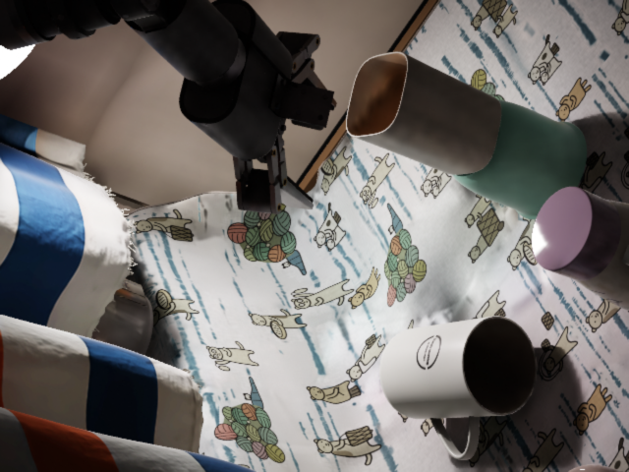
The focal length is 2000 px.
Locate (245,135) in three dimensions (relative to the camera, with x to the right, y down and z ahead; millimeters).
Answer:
(-48, -70, 1389)

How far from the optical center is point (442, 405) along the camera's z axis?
1622 millimetres

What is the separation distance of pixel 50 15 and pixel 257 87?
7.75 inches

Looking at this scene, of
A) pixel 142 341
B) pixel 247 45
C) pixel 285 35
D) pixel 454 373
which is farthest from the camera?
pixel 142 341

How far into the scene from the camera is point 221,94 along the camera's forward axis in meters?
1.363

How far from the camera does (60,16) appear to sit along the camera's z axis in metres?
1.232

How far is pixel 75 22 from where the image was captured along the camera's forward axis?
123.8cm

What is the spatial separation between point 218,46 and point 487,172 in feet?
1.223

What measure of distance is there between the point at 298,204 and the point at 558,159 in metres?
0.248

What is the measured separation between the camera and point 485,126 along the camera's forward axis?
5.267 feet

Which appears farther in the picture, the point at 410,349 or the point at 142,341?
the point at 142,341

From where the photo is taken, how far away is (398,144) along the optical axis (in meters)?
1.582

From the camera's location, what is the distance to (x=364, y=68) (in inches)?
63.55

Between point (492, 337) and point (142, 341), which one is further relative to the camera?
point (142, 341)

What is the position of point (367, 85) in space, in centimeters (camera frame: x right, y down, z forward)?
(4.3, -12.2, 162.0)

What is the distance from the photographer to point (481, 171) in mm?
1624

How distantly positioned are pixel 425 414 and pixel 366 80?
0.919 ft
